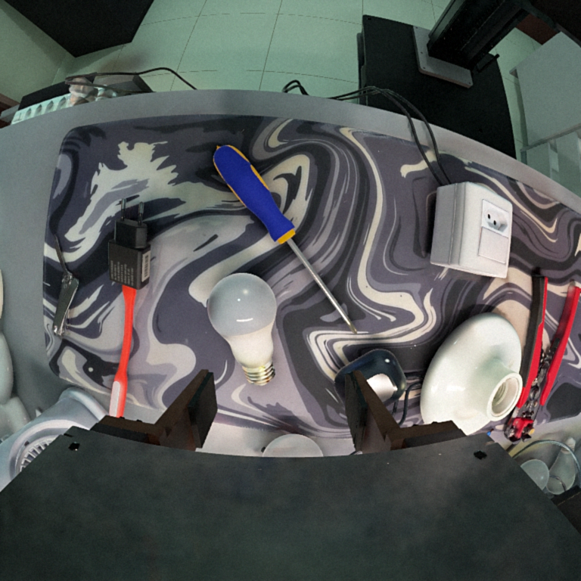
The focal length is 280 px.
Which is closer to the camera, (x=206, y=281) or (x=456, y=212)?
(x=456, y=212)

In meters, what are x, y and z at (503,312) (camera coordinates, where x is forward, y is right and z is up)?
(0.241, 0.226, -0.023)

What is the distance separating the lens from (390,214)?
0.755ft

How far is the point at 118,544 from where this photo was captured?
0.112ft

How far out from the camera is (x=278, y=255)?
235 millimetres

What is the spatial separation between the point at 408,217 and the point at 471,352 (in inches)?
5.40

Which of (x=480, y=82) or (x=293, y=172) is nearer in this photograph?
(x=293, y=172)

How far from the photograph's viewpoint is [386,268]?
236mm

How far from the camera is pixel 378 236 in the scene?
0.233m

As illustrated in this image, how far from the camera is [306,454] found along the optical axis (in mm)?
215

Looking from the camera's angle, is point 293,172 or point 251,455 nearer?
point 293,172

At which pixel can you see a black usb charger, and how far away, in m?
(132, 250), 0.204 m

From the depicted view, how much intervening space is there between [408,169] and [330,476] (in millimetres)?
246

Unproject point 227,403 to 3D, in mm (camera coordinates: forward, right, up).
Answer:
(254, -61, -109)

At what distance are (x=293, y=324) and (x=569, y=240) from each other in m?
0.361

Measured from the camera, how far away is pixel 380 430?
0.093 metres

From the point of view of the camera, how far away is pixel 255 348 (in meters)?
0.207

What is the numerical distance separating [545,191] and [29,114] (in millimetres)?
764
